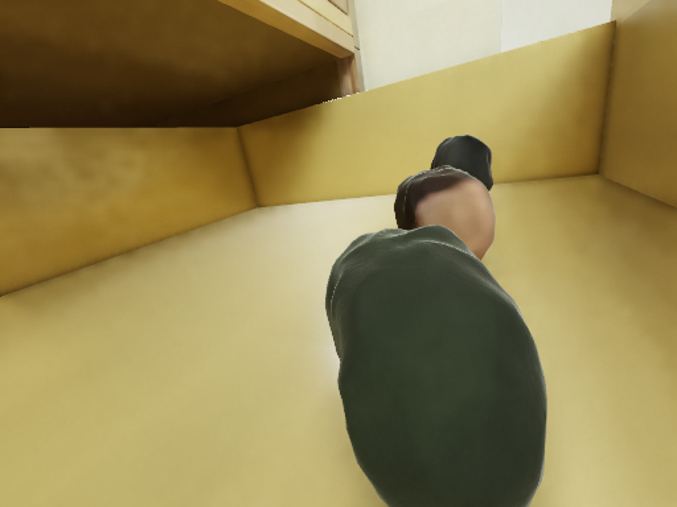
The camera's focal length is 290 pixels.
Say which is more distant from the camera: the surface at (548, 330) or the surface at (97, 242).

Farther: the surface at (97, 242)

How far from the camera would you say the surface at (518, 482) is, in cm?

Roughly 3.5 centimeters from the viewpoint.

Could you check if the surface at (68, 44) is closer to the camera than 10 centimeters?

No.

